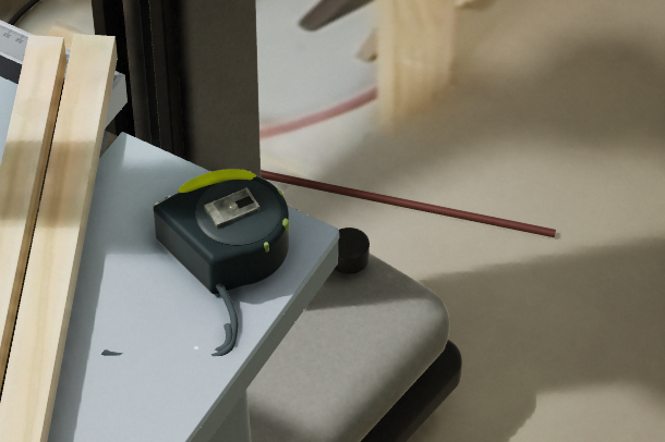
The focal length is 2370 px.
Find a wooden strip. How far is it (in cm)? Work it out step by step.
Position in the image: (76, 120)
Edges: (15, 327), (66, 337)
Apparent size = sqrt((66 - 15)^2 + (337 - 327)^2) = 52 px
Physical size: about 3.2 cm
Depth = focal length * physical size / apparent size = 2370 * 3.2 / 52 = 145.8 cm
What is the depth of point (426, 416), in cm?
239.2
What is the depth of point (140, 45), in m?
2.035
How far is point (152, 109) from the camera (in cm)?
211.2
